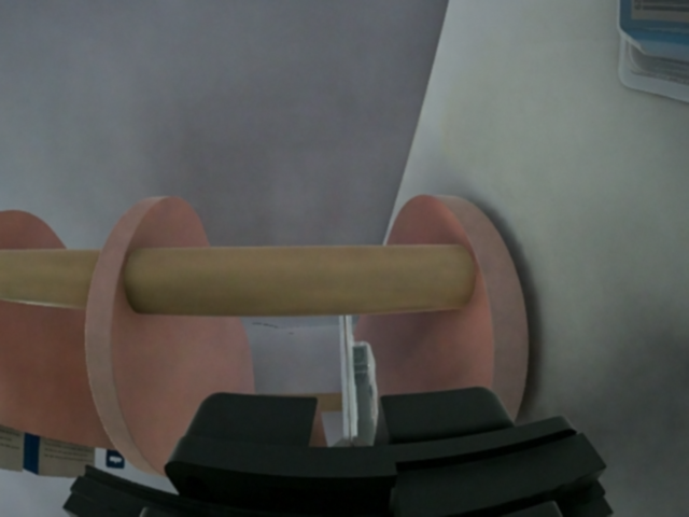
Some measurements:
farthest of the surface at <422, 24> and the surface at <537, 335> ... surface at <422, 24>
depth at the surface at <24, 394> (metres) ... 0.145
the surface at <81, 22> depth value (metres) ... 0.137
the surface at <517, 463> range from camera (metres) ... 0.030
distance camera to the surface at <136, 140> (metres) ... 0.243
distance the surface at <81, 22> to the surface at <385, 279> (metres) ... 0.301
the surface at <385, 279> distance to camera (metres) ... 0.123
